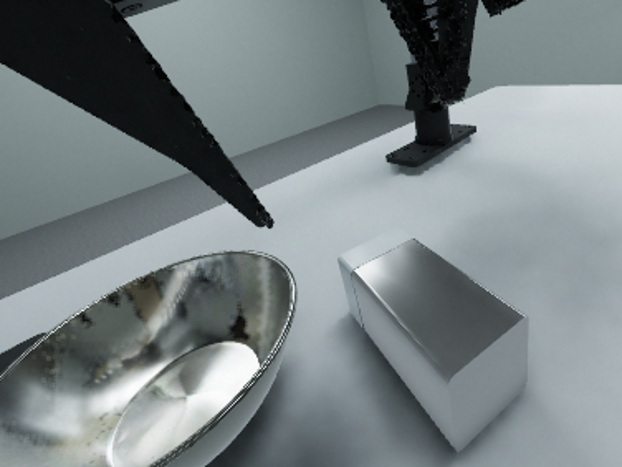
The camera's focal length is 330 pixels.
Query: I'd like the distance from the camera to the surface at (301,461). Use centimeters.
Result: 21.5 cm
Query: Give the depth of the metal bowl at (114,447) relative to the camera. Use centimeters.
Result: 26.8 cm
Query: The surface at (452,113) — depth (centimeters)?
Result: 72.7 cm
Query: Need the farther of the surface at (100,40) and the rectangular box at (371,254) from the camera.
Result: the rectangular box at (371,254)
